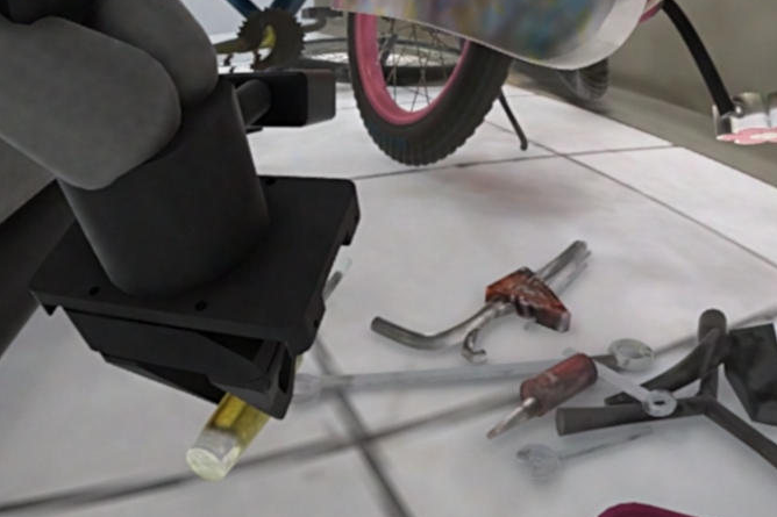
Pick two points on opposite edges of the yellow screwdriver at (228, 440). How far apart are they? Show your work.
Physical size ≈ 1.9 cm
Endpoints: (204, 424), (244, 452)
Apparent size = sqrt((244 - 204)^2 + (452 - 424)^2) = 49 px
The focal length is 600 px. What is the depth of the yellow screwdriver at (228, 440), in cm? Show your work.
Distance from the camera = focal length * physical size / apparent size = 600 * 1.9 / 49 = 23.3 cm
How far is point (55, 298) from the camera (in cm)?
17.9
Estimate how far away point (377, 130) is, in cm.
80.5
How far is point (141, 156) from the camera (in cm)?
13.7
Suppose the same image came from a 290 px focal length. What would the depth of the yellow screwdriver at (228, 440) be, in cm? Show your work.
Distance from the camera = focal length * physical size / apparent size = 290 * 1.9 / 49 = 11.2 cm
